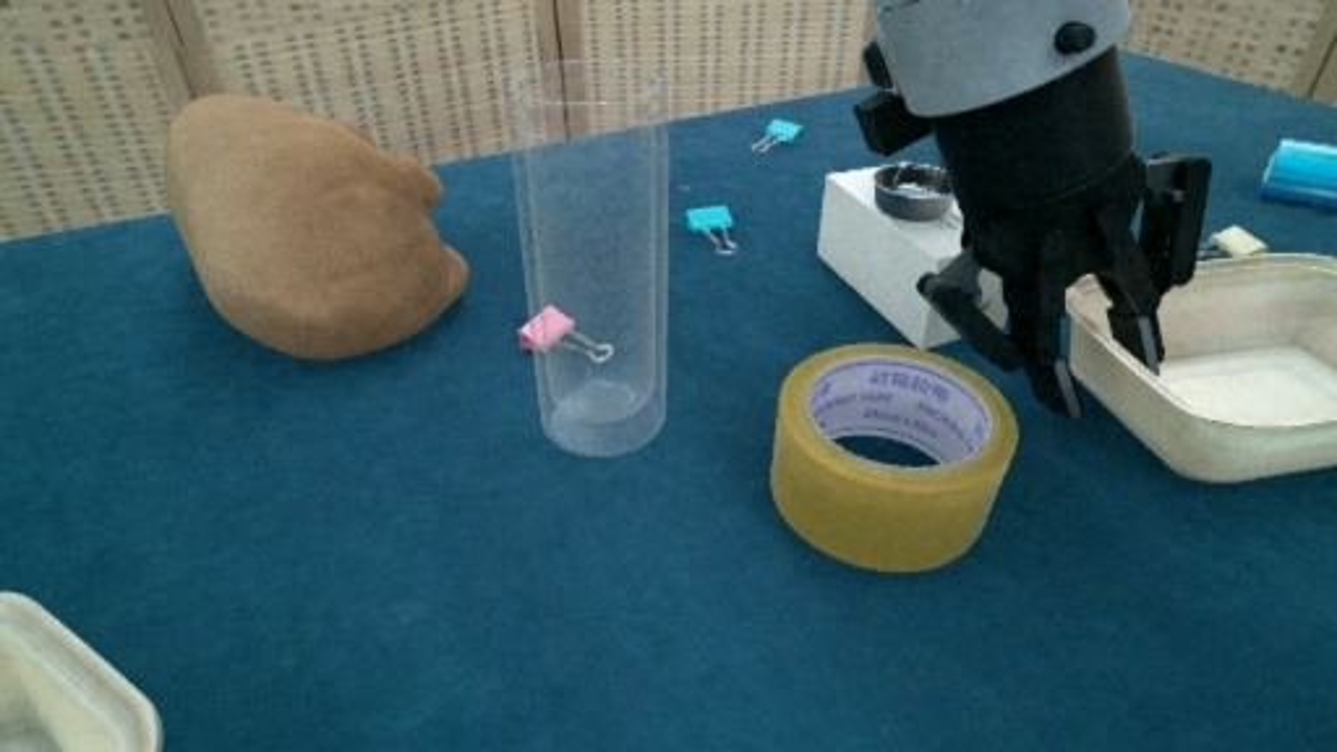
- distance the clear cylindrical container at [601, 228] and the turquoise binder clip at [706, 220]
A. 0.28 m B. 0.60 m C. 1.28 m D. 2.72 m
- A.
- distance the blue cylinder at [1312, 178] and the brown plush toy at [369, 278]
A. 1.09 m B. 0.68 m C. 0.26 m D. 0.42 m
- B.
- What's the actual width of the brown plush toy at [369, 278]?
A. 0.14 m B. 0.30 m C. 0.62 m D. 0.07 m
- A.
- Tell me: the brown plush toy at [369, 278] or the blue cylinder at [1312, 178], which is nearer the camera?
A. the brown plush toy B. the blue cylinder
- A.
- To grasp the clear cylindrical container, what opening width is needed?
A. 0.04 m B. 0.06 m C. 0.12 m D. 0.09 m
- B.
